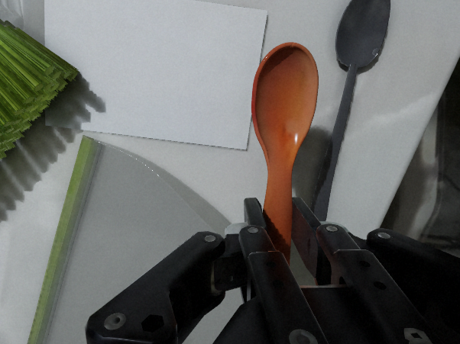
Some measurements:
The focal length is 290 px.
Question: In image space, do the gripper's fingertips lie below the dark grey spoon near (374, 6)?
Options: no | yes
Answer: yes

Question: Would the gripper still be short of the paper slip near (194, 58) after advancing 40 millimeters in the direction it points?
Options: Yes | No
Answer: Yes

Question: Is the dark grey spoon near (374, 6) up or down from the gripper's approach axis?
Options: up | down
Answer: up

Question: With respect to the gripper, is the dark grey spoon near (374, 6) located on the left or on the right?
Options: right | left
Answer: right

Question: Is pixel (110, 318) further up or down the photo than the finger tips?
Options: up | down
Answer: down

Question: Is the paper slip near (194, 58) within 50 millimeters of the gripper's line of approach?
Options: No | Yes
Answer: No

